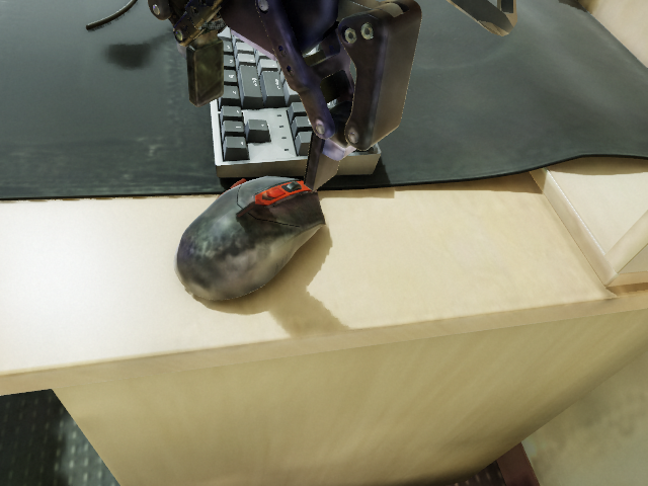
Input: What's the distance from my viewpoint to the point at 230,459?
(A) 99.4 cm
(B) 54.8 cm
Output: B
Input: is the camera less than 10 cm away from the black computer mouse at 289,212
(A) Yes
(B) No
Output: B
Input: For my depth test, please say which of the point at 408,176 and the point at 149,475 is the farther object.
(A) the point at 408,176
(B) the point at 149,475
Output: B
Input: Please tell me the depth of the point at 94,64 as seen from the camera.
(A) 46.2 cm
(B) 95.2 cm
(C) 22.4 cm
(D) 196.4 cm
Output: A
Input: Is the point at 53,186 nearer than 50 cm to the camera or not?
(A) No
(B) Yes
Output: B
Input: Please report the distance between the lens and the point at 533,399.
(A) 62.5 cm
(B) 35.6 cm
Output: A
